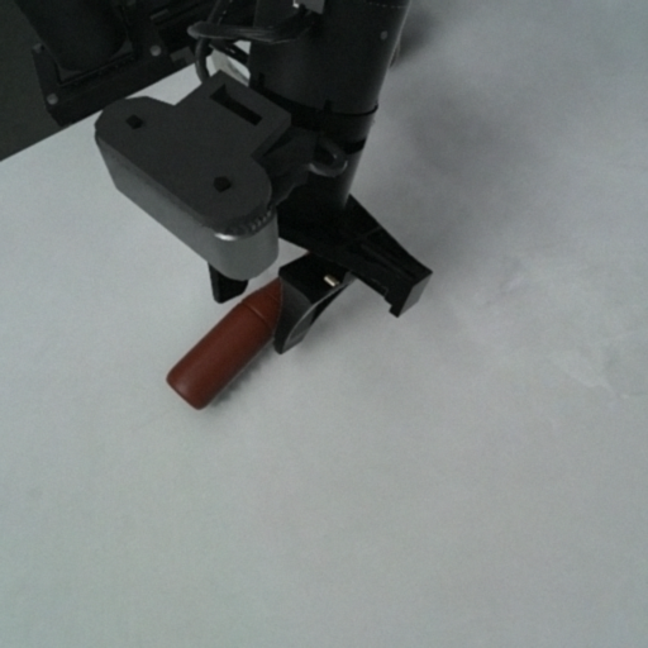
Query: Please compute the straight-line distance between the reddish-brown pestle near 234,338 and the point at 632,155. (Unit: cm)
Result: ~28.9 centimetres
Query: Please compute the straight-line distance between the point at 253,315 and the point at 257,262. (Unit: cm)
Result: ~12.8 centimetres
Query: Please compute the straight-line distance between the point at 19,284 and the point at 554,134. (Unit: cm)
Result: ~41.3 centimetres
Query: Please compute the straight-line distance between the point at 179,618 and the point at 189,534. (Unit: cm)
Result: ~4.0 centimetres
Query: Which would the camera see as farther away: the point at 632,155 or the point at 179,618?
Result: the point at 632,155
